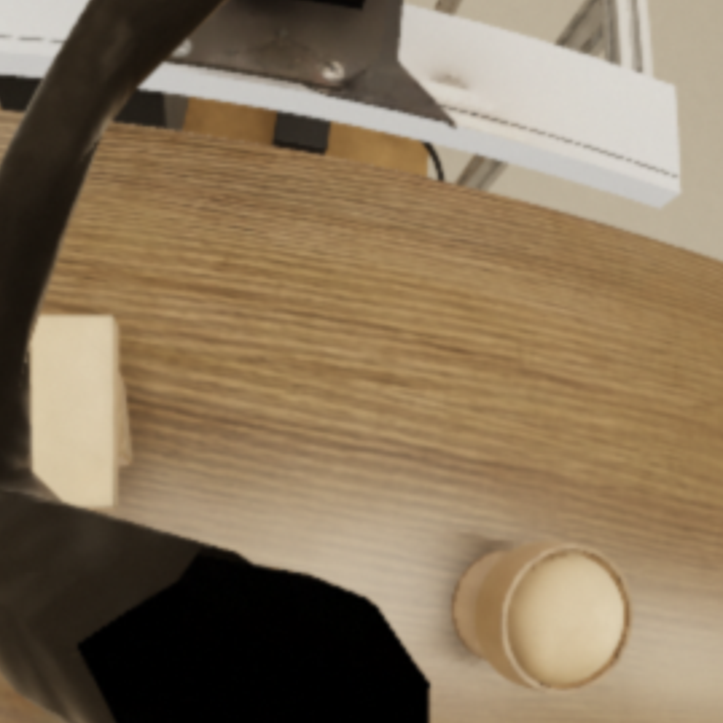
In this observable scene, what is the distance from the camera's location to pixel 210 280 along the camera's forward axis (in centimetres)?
30.0

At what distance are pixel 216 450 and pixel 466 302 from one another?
11.1cm

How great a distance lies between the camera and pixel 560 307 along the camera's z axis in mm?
326

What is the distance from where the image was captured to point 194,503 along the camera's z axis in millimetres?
281

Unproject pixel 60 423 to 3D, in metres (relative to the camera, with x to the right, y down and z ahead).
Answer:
(-0.090, 0.018, 0.236)

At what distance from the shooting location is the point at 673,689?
0.998 feet

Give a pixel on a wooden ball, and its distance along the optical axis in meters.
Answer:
[571,624], 0.229 meters

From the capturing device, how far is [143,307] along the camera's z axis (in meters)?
0.293

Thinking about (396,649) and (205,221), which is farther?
(205,221)

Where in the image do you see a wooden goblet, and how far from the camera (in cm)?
[485, 635], 24.8 cm

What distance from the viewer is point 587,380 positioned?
0.322m

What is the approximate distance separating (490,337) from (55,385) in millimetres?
164

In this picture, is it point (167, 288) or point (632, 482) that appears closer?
point (167, 288)

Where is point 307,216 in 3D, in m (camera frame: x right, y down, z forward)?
(-0.019, -0.055, 0.313)

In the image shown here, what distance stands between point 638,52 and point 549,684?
329mm

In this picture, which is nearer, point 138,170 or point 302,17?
point 138,170

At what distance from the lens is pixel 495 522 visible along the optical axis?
30.2cm

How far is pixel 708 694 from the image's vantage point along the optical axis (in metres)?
0.307

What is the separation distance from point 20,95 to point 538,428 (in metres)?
0.578
